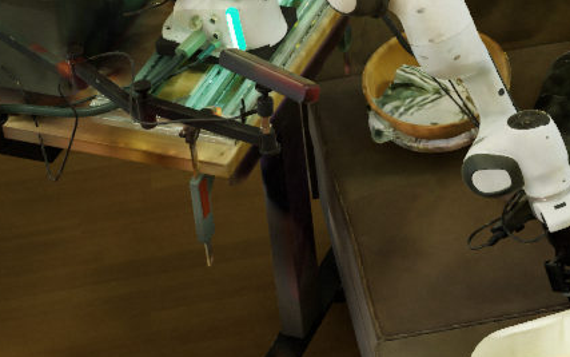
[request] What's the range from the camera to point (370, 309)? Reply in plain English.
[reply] The photo places point (370, 309) at a depth of 3.54 meters.
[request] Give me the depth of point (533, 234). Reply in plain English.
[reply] The distance from the camera to point (533, 234) is 3.64 meters.
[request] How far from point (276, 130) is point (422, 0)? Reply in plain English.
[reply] Straight-line distance, point (422, 0) to point (276, 130): 0.48 meters.
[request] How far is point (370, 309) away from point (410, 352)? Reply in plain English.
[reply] Measured point to point, point (370, 309) and point (410, 352) are 0.14 meters apart.
